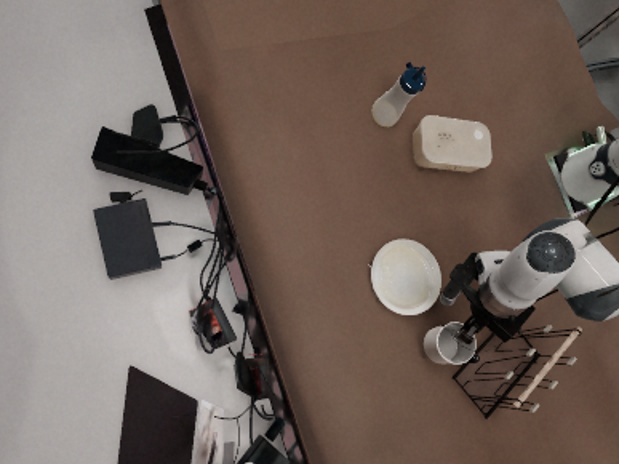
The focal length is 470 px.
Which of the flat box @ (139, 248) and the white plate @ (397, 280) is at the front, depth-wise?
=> The flat box
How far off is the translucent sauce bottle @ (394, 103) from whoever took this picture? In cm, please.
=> About 117.0 centimeters
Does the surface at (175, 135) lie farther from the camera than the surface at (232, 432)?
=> Yes
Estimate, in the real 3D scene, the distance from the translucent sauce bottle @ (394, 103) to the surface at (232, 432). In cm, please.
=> About 83.7 centimeters
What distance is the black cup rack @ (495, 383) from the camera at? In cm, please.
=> About 114.1 centimeters
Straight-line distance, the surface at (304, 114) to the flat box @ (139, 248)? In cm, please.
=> About 51.1 centimeters
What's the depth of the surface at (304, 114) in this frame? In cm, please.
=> About 119.5 centimeters
